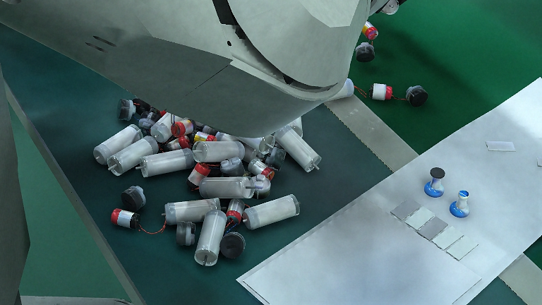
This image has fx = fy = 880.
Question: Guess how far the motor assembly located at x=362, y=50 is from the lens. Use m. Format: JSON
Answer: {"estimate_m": 1.011}

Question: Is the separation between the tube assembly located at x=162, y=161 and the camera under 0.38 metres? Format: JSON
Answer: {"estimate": false}

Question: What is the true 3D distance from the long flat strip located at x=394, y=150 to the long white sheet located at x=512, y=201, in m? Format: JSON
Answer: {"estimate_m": 0.133}

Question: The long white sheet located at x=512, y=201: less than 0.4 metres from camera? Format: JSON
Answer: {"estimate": false}

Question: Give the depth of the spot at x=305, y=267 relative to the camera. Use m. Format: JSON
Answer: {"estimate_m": 0.790}

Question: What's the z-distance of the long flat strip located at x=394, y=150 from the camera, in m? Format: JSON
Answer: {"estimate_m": 0.924}

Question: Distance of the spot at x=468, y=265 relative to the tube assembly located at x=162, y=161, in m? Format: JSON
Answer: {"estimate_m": 0.309}

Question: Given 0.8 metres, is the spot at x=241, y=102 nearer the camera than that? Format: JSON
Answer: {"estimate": true}

